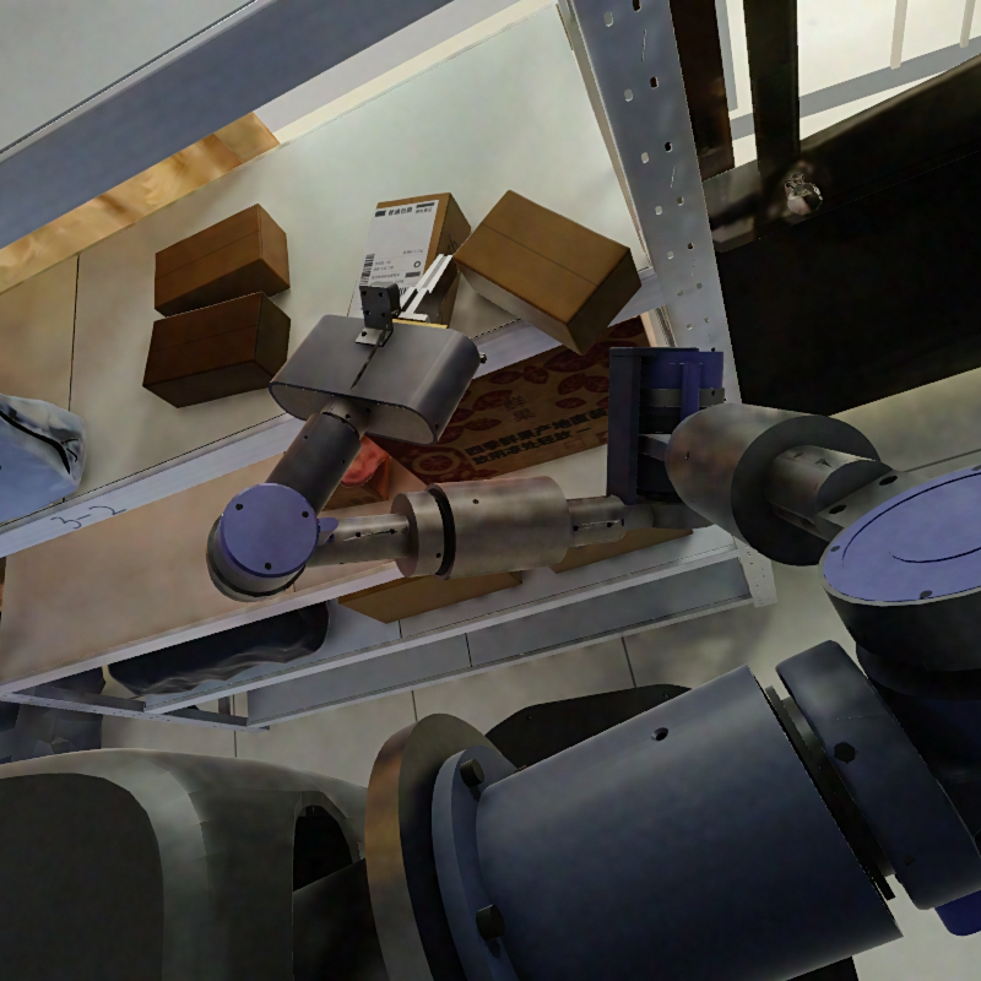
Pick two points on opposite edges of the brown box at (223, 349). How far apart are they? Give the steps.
Real size ≈ 16.0 cm
Opposite edges: (146, 367), (289, 334)
Apparent size = √((289 - 146)² + (367 - 334)²) = 147 px
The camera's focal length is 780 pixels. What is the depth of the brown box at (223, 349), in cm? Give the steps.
Distance from the camera = focal length · real size / apparent size = 780 · 16.0 / 147 = 84.9 cm
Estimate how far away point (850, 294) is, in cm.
150.9
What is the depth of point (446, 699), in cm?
211.5
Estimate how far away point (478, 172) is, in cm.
82.9
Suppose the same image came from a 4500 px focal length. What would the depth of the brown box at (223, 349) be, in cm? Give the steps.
Distance from the camera = focal length · real size / apparent size = 4500 · 16.0 / 147 = 489.8 cm
